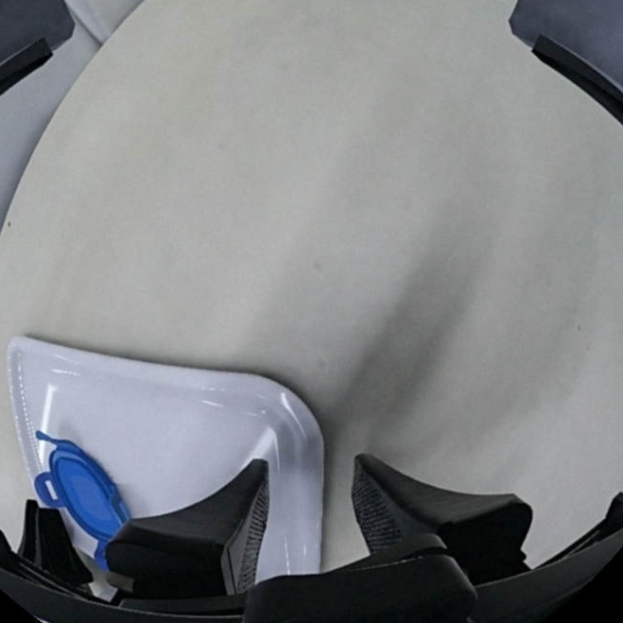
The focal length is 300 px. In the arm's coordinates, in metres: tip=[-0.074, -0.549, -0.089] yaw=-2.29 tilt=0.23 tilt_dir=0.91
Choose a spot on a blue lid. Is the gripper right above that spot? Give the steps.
Blue lid: at (73, 492)
Going straight down, the gripper lands at: (313, 470)
Gap right in the image ≈ -0.178 m
Gap up in the image ≈ -0.080 m
Image right, in the arm's axes = (cos(yaw), sin(yaw)) = (cos(-2.29), sin(-2.29)) = (-0.659, -0.752)
Image up, in the arm's axes = (-sin(yaw), cos(yaw)) = (0.752, -0.659)
Move = gap right · image right + gap up · image up = -0.178 · (-0.659, -0.752) + (-0.080) · (0.752, -0.659) = (0.057, 0.187) m
Goal = tip + move = (-0.074, -0.549) + (0.057, 0.187) = (-0.017, -0.362) m
Length of the move = √(0.057² + 0.187²) = 0.195 m
Lined up (within 0.02 m)? 0.195 ≥ 0.02, so no
